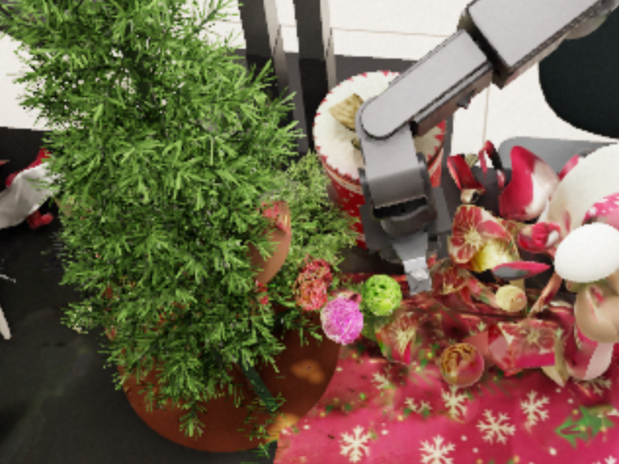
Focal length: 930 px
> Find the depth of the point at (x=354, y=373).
116.3 centimeters
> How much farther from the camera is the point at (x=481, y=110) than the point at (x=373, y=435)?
123.9 centimeters
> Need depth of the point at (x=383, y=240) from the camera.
109.6 centimeters
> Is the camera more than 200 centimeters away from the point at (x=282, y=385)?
no
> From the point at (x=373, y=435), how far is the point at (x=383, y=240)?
23.8 centimeters
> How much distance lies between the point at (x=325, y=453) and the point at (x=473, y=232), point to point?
31.8 centimeters
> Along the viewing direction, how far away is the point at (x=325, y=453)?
110.8 centimeters
